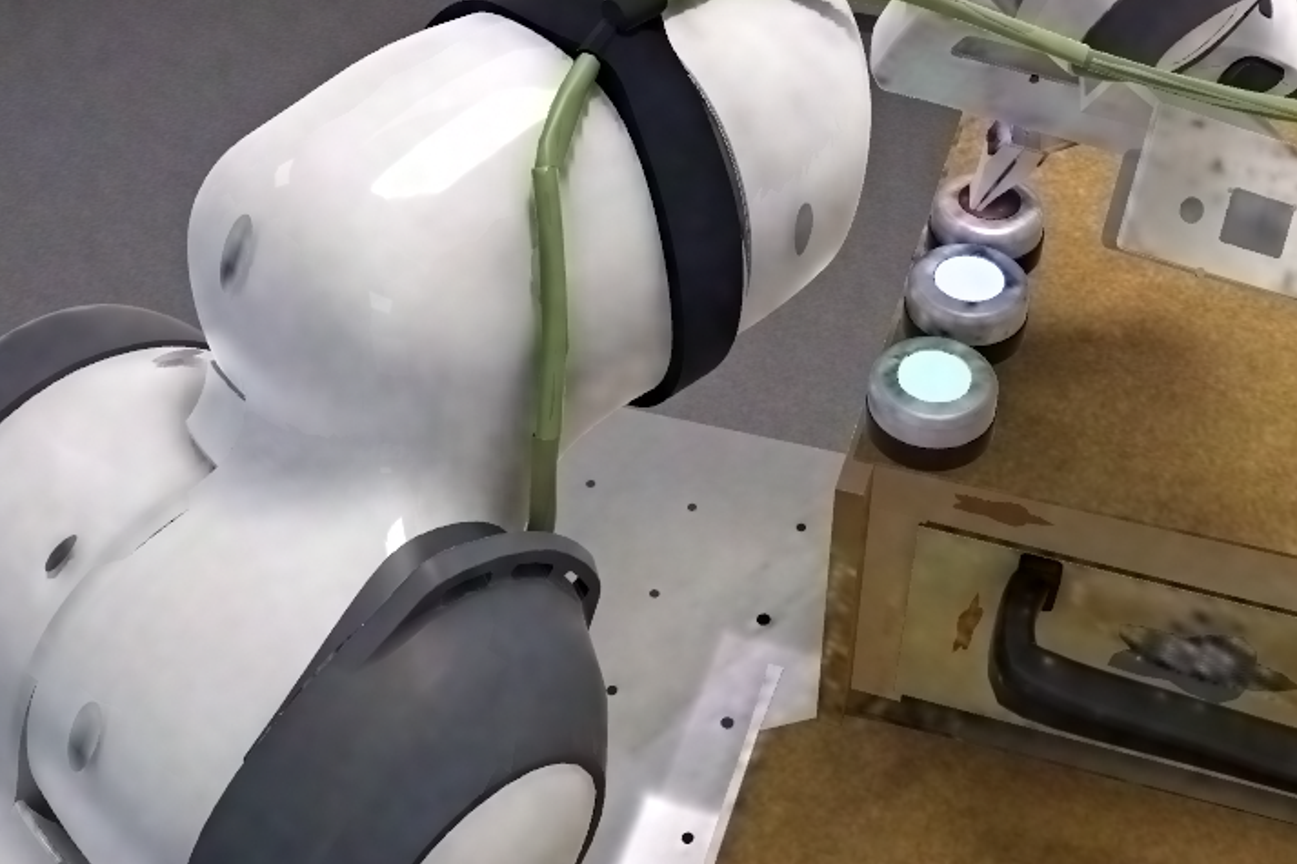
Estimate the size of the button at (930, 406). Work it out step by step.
True size ≈ 7.4 cm
Edge pixels: (926, 471), (935, 336)
Size in the image = √((935 − 926)² + (471 − 336)²) = 135 px
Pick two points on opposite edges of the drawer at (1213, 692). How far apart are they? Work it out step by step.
True size ≈ 9.4 cm
Edge pixels: (1194, 771), (1237, 596)
Size in the image = √((1237 − 1194)² + (771 − 596)²) = 180 px
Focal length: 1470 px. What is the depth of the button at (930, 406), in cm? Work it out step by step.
Distance = focal length × true size / size in the image = 1470 × 7.4 / 135 = 80.6 cm
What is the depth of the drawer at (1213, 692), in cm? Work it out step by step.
Distance = focal length × true size / size in the image = 1470 × 9.4 / 180 = 76.8 cm
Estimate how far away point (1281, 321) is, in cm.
86.7
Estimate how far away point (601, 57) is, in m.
0.34
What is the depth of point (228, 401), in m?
0.34
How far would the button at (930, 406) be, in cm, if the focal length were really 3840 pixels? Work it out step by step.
Distance = focal length × true size / size in the image = 3840 × 7.4 / 135 = 210.5 cm
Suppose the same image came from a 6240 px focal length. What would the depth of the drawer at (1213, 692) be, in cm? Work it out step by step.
Distance = focal length × true size / size in the image = 6240 × 9.4 / 180 = 325.9 cm
